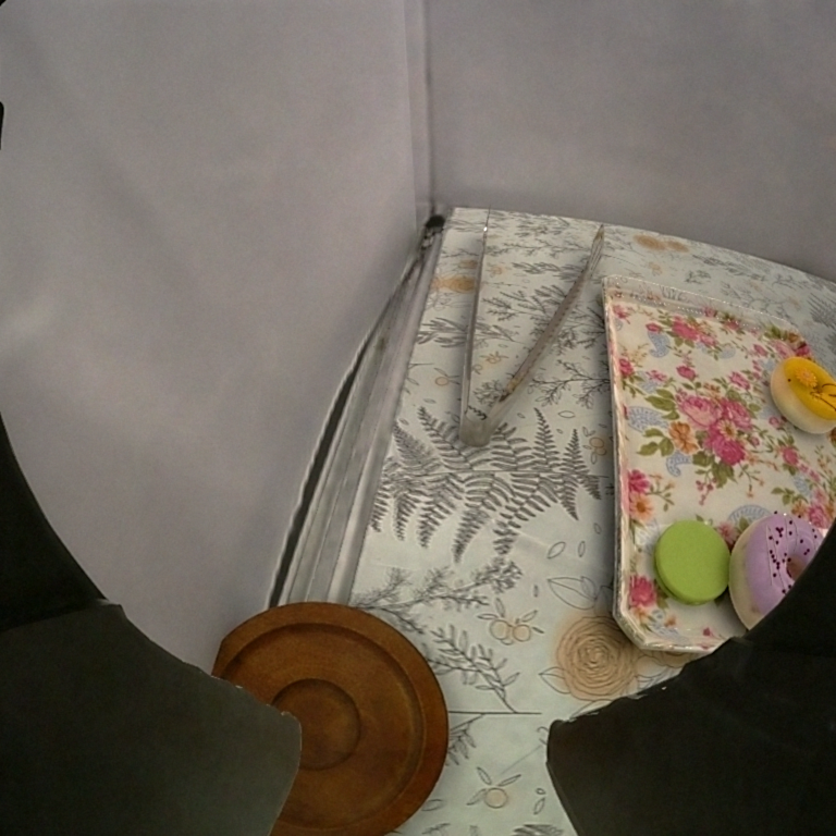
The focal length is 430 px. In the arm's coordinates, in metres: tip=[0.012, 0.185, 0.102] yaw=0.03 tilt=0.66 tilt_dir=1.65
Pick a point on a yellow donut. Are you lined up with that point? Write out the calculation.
Yellow donut: at (812, 406)
Where the gripper would land if lowered straight down: (428, 726)
Offset right in the image ≈ 0.273 m
Offset up in the image ≈ 0.146 m
Image right, in the arm's axes = (cos(yaw), sin(yaw)) = (cos(0.03), sin(0.03)) = (1.000, 0.030)
Image up, in the arm's axes = (-sin(yaw), cos(yaw)) = (-0.030, 1.000)
Move = offset right × image right + offset up × image up = 0.273 × (1.000, 0.030) + 0.146 × (-0.030, 1.000) = (0.269, 0.154) m
Target = tip + move = (0.012, 0.185) + (0.269, 0.154) = (0.281, 0.339) m
Distance to move = √(0.269² + 0.154²) = 0.310 m
Lined up (within 0.02 m)? 0.310 ≥ 0.02, so no
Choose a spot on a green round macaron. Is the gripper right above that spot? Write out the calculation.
Green round macaron: at (681, 553)
Where the gripper would land if lowered straight down: (428, 726)
Offset right in the image ≈ 0.125 m
Offset up in the image ≈ 0.066 m
Image right, in the arm's axes = (cos(yaw), sin(yaw)) = (cos(0.03), sin(0.03)) = (1.000, 0.030)
Image up, in the arm's axes = (-sin(yaw), cos(yaw)) = (-0.030, 1.000)
Move = offset right × image right + offset up × image up = 0.125 × (1.000, 0.030) + 0.066 × (-0.030, 1.000) = (0.123, 0.070) m
Target = tip + move = (0.012, 0.185) + (0.123, 0.070) = (0.135, 0.255) m
Distance to move = √(0.123² + 0.070²) = 0.142 m
Lined up (within 0.02 m)? 0.142 ≥ 0.02, so no
